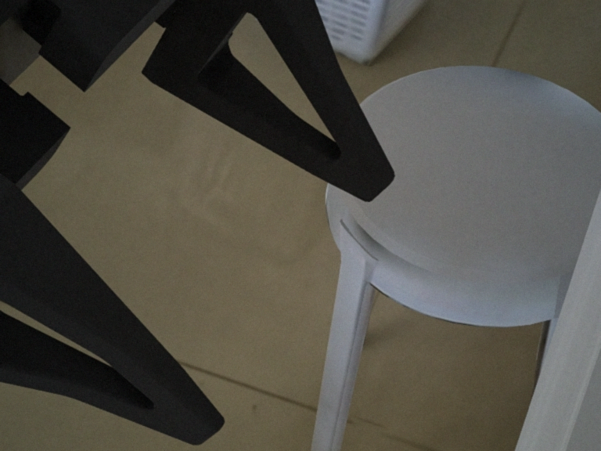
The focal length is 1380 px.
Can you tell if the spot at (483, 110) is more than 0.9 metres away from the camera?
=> Yes.
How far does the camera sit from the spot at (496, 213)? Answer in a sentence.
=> It's about 1.28 metres away.
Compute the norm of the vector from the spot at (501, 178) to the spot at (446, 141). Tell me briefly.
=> Estimated: 0.07 metres.
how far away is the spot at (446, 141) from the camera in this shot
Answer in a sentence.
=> I'd say 1.34 metres.
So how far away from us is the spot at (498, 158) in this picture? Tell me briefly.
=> Approximately 1.32 metres.
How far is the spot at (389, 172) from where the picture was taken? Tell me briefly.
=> 0.37 metres or so.
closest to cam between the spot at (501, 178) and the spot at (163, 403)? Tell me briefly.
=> Should be the spot at (163, 403).
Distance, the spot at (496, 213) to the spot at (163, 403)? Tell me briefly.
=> 0.99 metres
